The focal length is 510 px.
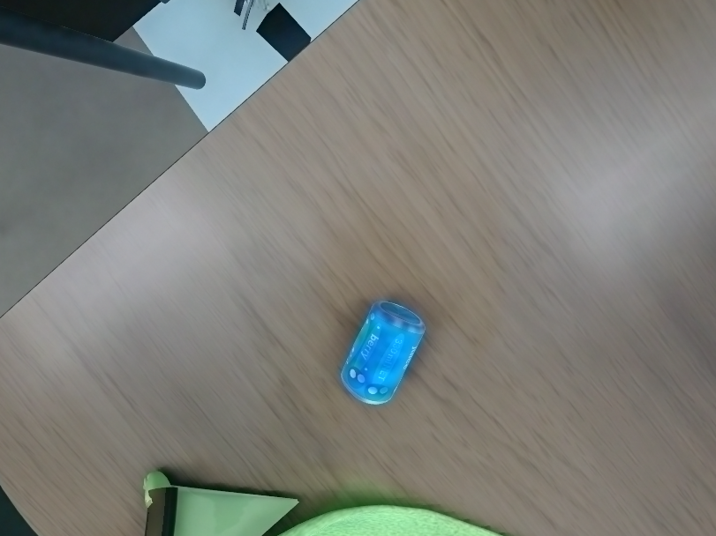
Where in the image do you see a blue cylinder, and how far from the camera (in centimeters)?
(390, 339), 18.3 centimeters

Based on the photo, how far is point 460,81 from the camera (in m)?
0.181

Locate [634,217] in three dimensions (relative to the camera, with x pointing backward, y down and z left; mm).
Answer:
(-186, -19, -102)

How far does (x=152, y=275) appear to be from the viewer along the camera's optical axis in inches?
8.27

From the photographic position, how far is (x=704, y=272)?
18.8 centimetres

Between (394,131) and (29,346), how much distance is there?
0.582 feet

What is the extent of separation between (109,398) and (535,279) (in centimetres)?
18.6

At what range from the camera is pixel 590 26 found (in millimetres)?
172

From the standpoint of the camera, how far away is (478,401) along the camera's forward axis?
21.0cm

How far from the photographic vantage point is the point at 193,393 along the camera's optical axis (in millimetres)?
222

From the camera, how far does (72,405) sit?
0.750 feet

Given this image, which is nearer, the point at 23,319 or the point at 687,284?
the point at 687,284

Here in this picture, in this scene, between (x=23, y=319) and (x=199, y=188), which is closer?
(x=199, y=188)

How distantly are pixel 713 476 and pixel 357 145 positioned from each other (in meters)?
0.200

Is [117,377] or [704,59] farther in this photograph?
[117,377]

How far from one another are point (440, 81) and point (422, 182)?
0.119 ft

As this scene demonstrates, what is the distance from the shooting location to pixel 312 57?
0.602 feet

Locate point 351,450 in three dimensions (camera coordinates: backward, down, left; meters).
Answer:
(-0.221, 0.078, 0.002)
